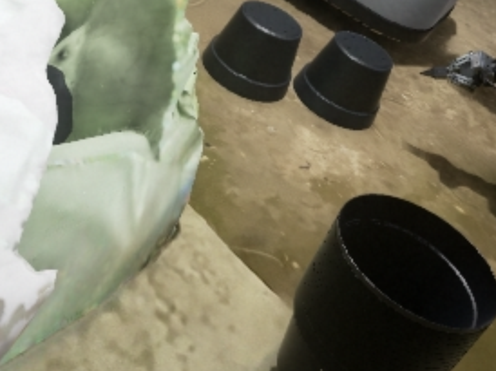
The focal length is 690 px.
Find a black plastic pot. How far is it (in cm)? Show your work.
Pixel: (265, 42)
Endpoints: (237, 95), (267, 3)
Span in pixels = √((267 - 237)² + (95 - 3)²) = 97 px
Actual span ≈ 22.9 cm
Distance = focal length · actual span / span in pixels = 690 · 22.9 / 97 = 162.9 cm
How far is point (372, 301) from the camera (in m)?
0.796
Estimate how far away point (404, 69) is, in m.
2.003
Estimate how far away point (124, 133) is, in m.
1.037
